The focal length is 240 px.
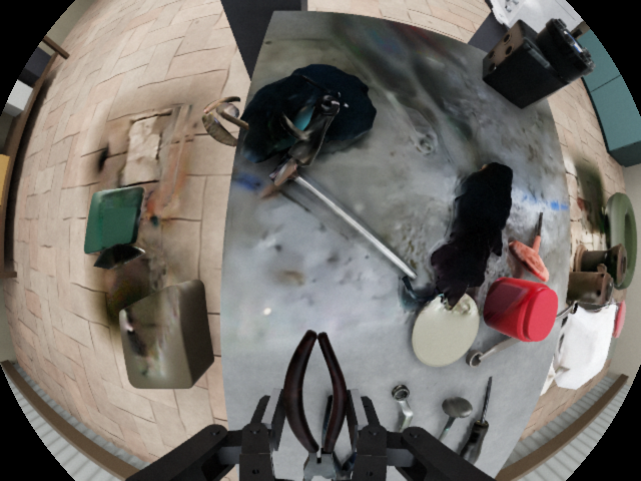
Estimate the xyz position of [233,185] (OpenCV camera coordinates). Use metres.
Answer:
(-0.084, -0.053, 0.214)

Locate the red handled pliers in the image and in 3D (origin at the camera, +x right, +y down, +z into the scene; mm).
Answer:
[341,394], at (12, 88, 116)

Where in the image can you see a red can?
(511, 305)

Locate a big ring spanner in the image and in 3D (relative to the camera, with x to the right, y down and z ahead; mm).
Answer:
(492, 351), at (197, 127, 200)

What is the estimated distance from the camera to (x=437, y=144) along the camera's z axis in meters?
0.222

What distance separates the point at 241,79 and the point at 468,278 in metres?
0.680

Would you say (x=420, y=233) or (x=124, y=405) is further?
(x=124, y=405)

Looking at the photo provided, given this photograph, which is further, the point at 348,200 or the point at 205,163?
the point at 205,163

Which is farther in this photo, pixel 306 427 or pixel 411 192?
pixel 411 192

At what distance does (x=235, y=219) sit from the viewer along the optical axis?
0.214m

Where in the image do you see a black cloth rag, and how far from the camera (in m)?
(486, 226), 0.206 m

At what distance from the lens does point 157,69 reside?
1.664ft

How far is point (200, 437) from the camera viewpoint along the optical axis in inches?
2.72

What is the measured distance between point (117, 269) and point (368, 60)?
744 millimetres

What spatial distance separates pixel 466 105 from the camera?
22.5 cm

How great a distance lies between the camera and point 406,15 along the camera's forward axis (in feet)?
1.831

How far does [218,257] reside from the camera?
0.509m

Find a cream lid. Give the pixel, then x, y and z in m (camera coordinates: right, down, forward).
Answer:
(440, 333), at (0.122, 0.095, 0.208)

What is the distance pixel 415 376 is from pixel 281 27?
1.506 feet

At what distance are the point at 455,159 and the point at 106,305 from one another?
878 millimetres

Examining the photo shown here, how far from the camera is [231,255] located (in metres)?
0.213

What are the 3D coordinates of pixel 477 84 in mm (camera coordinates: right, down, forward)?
(217, -216, 227)

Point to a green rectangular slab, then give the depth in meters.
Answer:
(114, 211), 0.468 meters
